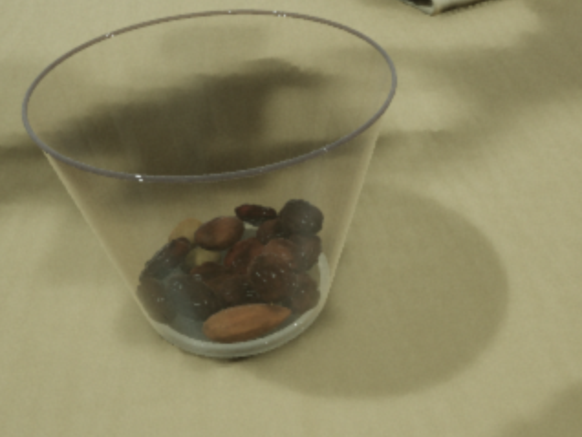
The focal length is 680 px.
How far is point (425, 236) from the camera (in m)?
0.214
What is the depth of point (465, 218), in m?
0.220
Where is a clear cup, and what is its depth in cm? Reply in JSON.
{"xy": [132, 125], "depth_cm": 19.8}
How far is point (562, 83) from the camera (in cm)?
29.8
